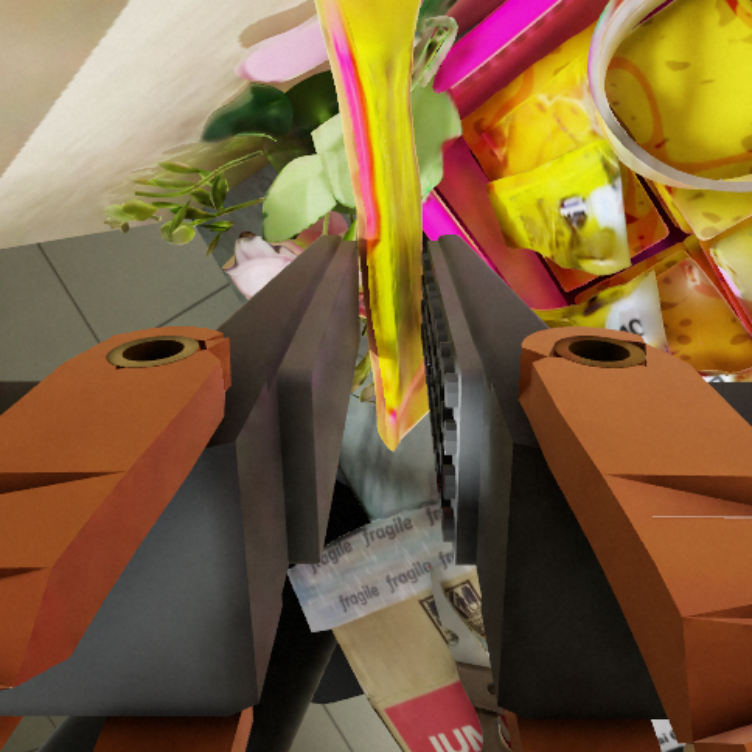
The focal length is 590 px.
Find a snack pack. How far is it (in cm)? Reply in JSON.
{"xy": [589, 213], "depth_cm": 23.2}
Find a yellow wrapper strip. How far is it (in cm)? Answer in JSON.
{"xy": [381, 8], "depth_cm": 9.1}
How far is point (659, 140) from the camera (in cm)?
22.1
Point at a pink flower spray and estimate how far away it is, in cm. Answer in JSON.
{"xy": [317, 176], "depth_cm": 18.8}
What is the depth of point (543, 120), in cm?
24.4
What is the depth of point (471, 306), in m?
0.066
